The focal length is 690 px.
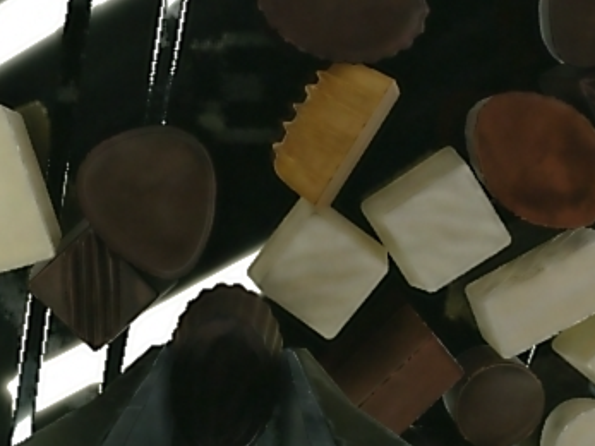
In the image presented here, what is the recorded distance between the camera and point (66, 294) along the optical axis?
0.526ft

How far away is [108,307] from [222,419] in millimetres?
44

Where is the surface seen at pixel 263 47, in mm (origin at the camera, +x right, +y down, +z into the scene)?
(-8, -42, 168)

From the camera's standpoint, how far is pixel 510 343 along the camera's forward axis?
165 mm

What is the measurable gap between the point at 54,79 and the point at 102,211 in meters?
0.04

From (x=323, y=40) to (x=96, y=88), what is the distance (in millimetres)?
57

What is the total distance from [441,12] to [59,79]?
0.303ft

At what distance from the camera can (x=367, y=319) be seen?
18.3 cm

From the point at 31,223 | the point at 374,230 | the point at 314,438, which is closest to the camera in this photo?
the point at 314,438

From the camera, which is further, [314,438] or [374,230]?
[374,230]

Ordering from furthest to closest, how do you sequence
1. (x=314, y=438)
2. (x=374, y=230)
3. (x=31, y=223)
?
(x=374, y=230) > (x=31, y=223) > (x=314, y=438)

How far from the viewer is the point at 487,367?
17.0 cm

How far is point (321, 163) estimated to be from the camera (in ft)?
0.50

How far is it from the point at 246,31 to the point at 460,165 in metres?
0.06

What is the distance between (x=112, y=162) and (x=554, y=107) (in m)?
0.10

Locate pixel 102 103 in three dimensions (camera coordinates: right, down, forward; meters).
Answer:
(-0.048, -0.029, 0.169)

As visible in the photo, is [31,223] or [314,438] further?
[31,223]

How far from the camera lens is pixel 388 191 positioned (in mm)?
173

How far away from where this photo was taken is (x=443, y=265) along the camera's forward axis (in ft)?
0.54

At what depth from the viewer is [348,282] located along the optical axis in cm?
16.4

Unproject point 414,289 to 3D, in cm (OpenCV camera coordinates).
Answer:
(3.0, 1.7, 18.2)

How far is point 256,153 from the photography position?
0.567 feet
